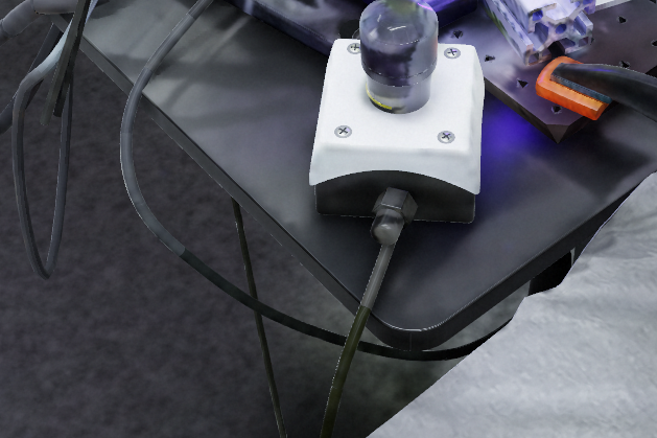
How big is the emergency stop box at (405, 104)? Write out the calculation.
Physical span ~ 11.5 cm
Edges: (384, 244), (422, 1)
Span in pixels = sqrt((422 - 384)**2 + (244 - 1)**2) = 246 px
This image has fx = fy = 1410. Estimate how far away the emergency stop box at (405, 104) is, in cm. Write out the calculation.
Depth = focal length * physical span / span in pixels = 1410 * 11.5 / 246 = 65.9 cm
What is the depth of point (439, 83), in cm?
68.3
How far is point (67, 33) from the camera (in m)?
0.737
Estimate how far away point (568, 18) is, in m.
0.740
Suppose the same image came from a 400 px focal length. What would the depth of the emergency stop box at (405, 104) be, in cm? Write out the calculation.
Depth = focal length * physical span / span in pixels = 400 * 11.5 / 246 = 18.7 cm
